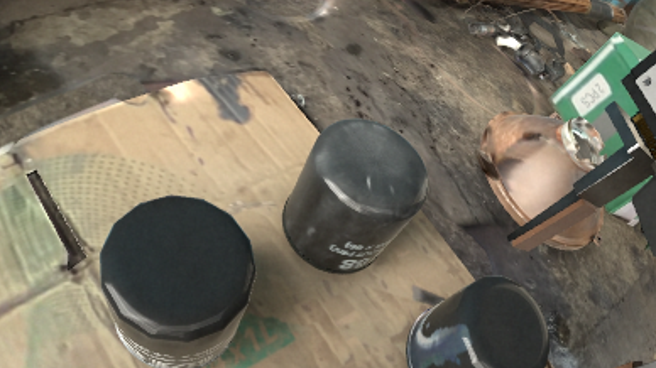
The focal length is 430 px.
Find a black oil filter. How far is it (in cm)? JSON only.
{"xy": [335, 206], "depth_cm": 20.7}
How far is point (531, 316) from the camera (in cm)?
21.2
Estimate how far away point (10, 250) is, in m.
0.206
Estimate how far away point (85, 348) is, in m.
0.197
